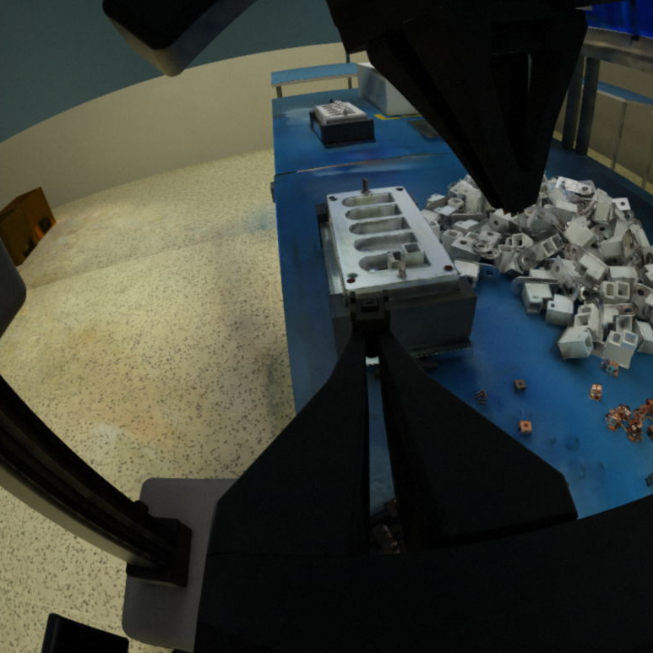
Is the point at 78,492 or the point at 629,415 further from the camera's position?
the point at 78,492

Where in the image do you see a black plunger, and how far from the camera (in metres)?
(367,311), 0.101 metres

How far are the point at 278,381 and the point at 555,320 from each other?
1212mm

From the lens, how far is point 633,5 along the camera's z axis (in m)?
0.197

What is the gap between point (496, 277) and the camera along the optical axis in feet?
1.064

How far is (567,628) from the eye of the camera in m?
0.028

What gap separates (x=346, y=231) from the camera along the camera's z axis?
304mm

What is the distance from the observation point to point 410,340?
271 mm

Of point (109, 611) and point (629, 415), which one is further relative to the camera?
point (109, 611)

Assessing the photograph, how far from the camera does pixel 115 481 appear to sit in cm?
114.6

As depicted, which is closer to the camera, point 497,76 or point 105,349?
point 497,76

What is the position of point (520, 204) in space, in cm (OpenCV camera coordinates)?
(7.2, -4.5, 12.4)

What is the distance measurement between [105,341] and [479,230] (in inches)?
73.06

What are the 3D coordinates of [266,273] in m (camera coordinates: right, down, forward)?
(-0.310, -0.272, 1.939)

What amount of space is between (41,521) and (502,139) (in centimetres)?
164.6

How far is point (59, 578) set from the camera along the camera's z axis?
0.864 metres

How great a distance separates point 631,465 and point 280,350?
139.8 centimetres

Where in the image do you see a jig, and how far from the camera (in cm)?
[349, 134], 66.8 cm

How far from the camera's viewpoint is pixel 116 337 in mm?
1715
